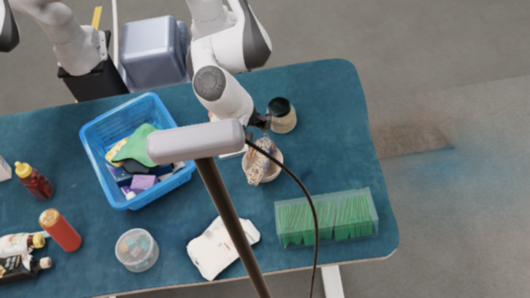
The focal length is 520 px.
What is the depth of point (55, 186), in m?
1.600
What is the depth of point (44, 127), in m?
1.748
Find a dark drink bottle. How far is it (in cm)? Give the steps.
Location: (29, 263)
Edge pixels: (17, 255), (22, 281)
Size in pixels = sqrt((22 - 17)**2 + (281 - 255)**2) = 26 px
Real size ~ 7.3 cm
Distance from the camera = focal length * real size / size in pixels = 520 * 7.3 / 26 = 146.0 cm
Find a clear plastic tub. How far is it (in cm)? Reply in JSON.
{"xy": [148, 263], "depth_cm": 137.5}
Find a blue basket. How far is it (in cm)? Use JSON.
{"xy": [88, 136], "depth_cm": 159.2}
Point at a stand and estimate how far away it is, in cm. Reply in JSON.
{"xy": [164, 143], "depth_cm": 46.4}
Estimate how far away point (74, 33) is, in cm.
175.1
